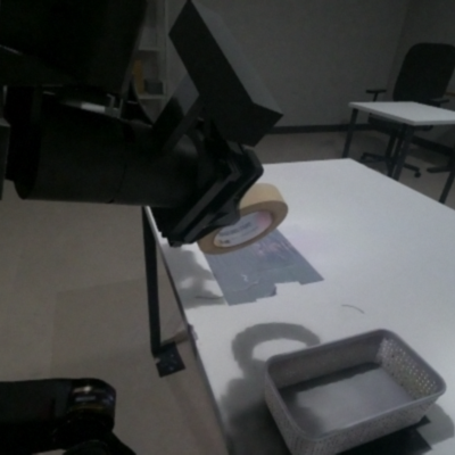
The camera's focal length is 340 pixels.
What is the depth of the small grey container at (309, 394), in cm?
38.0
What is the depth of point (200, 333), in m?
0.484
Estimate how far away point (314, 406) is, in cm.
39.3
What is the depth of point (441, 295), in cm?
58.7
